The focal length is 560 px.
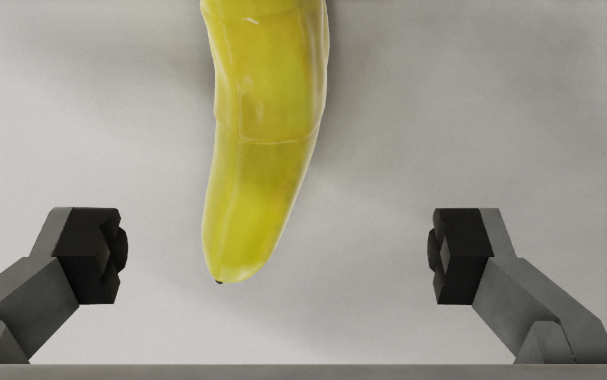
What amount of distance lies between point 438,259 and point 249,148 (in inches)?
2.91

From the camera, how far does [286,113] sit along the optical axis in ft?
0.56

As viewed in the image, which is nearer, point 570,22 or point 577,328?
point 577,328

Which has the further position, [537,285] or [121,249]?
[121,249]

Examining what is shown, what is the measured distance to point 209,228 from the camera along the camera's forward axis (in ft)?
0.70

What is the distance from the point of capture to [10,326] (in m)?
0.12

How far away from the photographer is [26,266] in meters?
0.12

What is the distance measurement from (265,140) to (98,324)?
190 mm

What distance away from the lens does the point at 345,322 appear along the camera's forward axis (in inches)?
12.15

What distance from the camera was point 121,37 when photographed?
7.55 inches

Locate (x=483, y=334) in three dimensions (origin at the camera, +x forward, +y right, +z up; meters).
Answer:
(0.317, 0.102, -0.082)

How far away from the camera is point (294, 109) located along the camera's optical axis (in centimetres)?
17.1

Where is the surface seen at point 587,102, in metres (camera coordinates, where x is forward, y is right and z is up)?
(0.209, 0.106, 0.033)

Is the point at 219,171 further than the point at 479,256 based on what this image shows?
Yes

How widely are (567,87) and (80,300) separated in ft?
0.58

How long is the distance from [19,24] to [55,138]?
0.159ft

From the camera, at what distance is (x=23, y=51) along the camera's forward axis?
196 millimetres
